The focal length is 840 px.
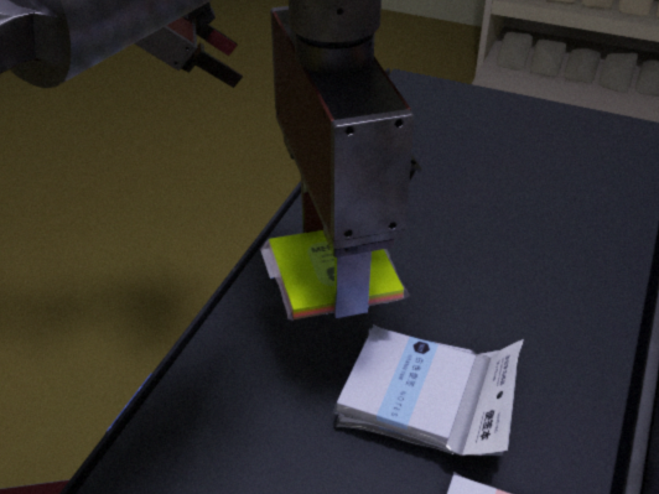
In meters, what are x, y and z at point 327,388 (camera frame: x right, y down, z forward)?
(-0.002, 0.104, 0.618)

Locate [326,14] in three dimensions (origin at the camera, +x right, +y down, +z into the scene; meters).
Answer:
(-0.002, -0.124, 0.443)

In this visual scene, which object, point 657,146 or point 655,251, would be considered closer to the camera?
point 655,251

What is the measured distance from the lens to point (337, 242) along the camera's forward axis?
47.6 centimetres

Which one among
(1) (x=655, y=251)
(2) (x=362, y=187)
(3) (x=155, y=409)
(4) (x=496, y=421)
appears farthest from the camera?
(1) (x=655, y=251)

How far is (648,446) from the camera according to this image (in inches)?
23.60

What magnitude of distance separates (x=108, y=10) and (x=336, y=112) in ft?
0.64

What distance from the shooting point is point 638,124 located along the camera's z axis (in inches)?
35.55

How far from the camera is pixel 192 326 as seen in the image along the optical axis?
667 millimetres

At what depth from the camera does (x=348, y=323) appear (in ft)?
2.19

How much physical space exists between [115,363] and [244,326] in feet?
5.23

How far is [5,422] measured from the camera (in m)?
2.01

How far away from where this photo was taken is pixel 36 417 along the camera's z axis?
6.650ft

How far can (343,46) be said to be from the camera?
0.46 meters

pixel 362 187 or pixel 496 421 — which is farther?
pixel 496 421

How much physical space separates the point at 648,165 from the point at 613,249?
148 millimetres

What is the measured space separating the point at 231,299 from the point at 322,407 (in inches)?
5.29

